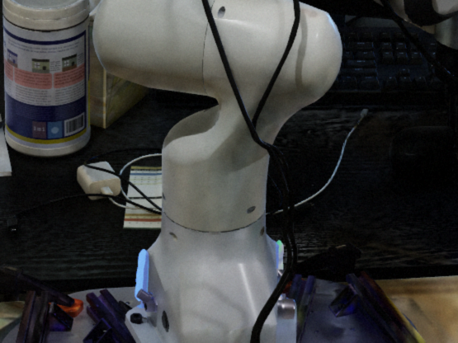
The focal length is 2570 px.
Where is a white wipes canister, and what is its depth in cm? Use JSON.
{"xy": [40, 117], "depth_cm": 317.6}
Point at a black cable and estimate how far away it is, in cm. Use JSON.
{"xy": [12, 223], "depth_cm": 305.2}
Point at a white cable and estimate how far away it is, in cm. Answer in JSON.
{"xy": [363, 113], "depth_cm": 332.5}
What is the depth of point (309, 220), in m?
3.11
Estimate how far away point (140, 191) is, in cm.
307.1
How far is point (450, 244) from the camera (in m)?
3.07
